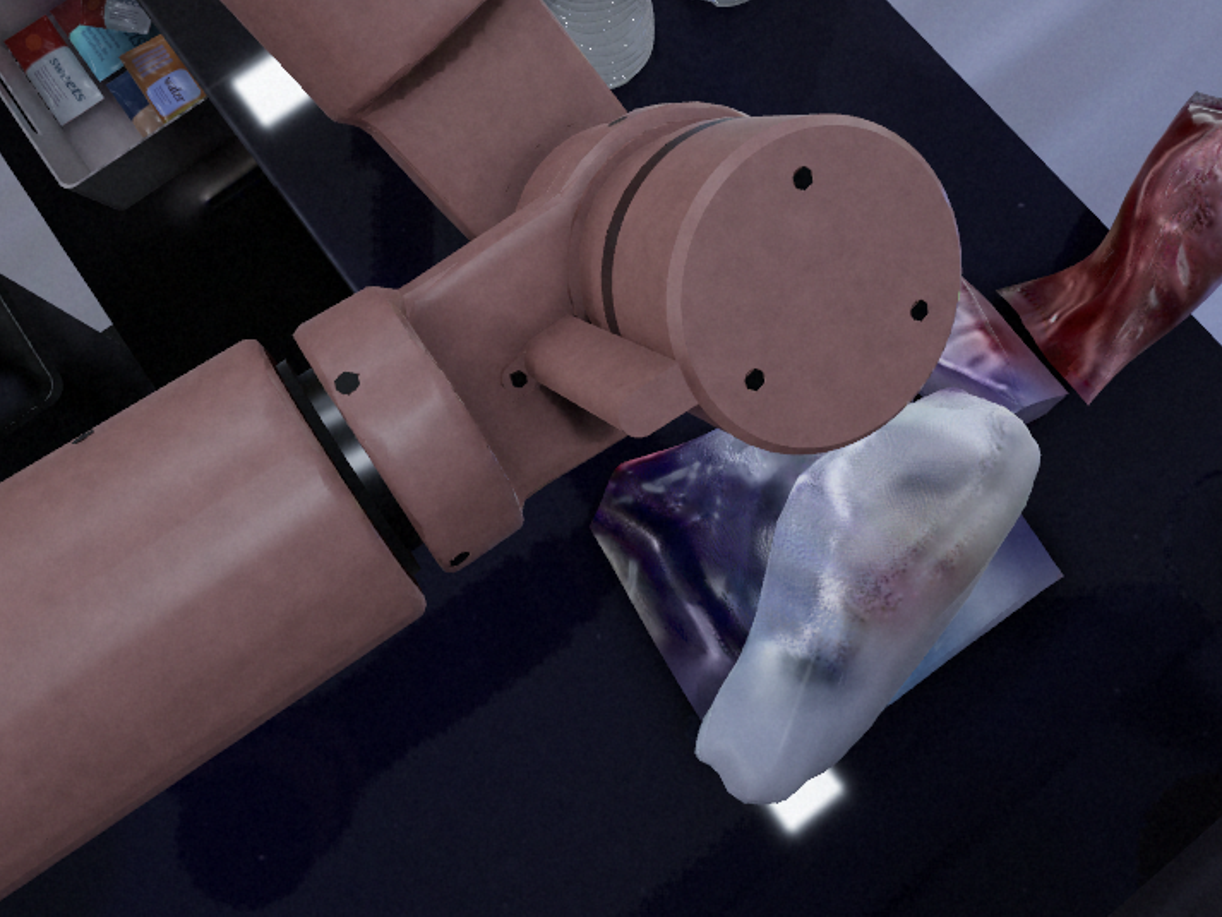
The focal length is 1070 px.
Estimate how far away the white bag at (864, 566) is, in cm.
43.3
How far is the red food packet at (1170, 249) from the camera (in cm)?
46.0
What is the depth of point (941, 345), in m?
0.22
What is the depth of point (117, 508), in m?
0.20
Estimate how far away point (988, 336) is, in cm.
47.6
